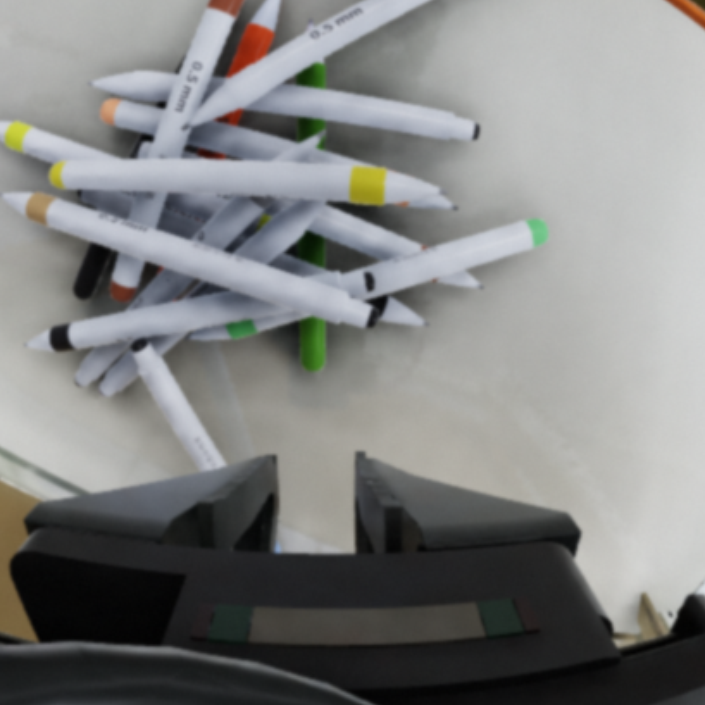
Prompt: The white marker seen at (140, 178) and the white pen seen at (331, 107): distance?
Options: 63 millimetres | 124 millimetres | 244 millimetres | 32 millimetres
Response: 63 millimetres

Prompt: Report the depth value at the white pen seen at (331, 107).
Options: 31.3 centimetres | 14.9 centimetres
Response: 14.9 centimetres

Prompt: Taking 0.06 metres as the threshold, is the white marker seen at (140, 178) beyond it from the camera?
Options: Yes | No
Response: Yes

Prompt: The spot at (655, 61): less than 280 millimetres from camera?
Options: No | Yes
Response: Yes

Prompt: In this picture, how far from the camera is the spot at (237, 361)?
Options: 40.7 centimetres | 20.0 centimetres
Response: 20.0 centimetres

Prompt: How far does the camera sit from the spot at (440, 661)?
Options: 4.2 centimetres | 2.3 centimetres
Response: 4.2 centimetres

